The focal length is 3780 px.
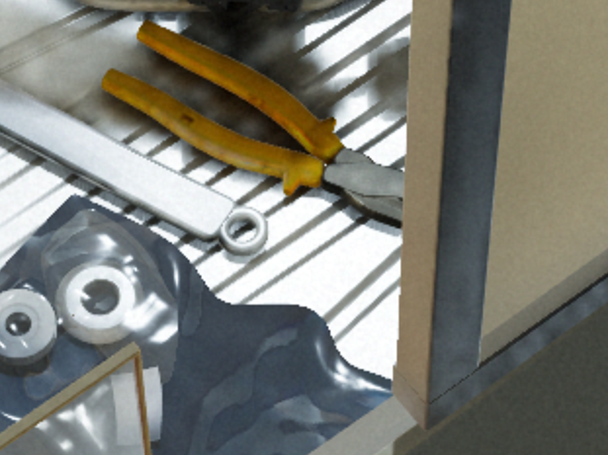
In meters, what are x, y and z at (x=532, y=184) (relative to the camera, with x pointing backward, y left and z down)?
(-1.468, -0.089, -0.017)

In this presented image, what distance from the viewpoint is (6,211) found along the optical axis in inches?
82.64

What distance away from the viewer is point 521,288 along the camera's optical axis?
5.095 ft

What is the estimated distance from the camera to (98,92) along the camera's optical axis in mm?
2133

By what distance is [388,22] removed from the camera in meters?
2.15

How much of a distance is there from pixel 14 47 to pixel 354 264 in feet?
0.78

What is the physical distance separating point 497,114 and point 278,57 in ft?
2.60

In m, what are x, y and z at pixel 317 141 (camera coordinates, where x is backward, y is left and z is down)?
(-2.102, -0.008, -0.048)

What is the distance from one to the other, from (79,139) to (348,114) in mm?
153

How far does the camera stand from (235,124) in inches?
83.57

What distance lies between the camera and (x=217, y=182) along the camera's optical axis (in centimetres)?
210.7

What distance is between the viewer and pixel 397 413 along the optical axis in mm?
1612

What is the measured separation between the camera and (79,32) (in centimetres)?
215.1
